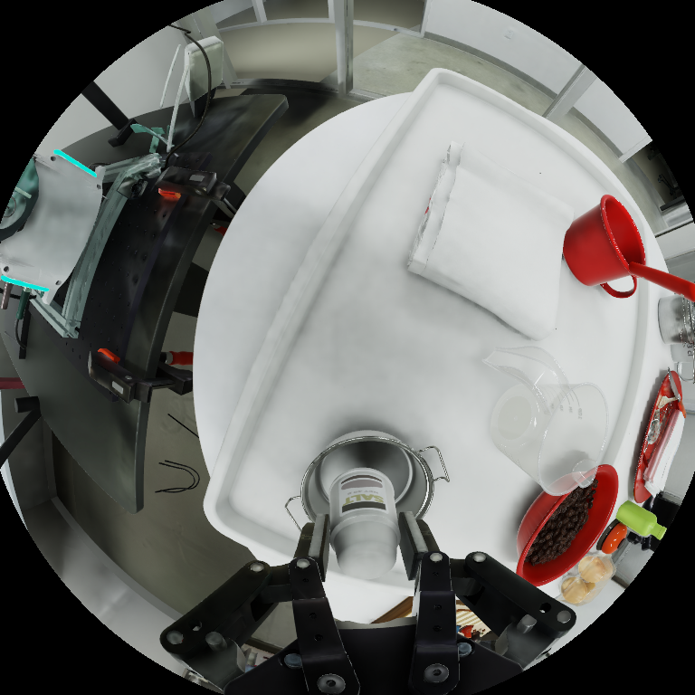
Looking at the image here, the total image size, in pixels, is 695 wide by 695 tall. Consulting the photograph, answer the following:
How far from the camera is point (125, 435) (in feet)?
0.66

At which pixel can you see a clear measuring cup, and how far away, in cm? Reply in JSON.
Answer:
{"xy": [561, 415], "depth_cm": 16.8}

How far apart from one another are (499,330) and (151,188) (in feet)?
1.37

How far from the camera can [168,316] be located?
0.712ft

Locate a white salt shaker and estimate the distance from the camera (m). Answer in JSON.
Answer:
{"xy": [350, 492], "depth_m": 0.131}

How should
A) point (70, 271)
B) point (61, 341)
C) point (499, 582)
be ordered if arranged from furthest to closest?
point (61, 341)
point (70, 271)
point (499, 582)

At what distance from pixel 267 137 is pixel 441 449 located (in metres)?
1.54

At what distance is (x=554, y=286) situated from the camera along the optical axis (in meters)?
0.17

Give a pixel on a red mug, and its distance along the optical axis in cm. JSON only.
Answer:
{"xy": [595, 241], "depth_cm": 14.7}

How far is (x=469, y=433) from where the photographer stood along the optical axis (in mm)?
201

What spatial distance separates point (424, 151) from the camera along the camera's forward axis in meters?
0.21

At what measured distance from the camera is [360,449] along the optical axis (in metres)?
0.20

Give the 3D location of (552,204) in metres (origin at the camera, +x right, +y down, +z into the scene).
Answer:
(0.204, -0.143, 0.165)

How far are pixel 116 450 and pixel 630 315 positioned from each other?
0.71 m

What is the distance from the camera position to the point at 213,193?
0.18 metres

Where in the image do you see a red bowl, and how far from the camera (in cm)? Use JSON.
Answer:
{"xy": [538, 518], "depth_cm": 15.6}

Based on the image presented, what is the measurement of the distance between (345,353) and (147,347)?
0.661 ft

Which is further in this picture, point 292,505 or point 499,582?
point 292,505

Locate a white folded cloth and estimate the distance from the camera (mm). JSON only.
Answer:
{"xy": [499, 221], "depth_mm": 178}

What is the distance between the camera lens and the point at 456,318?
8.05 inches

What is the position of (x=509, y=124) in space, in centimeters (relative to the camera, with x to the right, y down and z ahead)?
(23.3, -32.2, 21.1)

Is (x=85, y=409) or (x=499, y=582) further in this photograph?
(x=85, y=409)
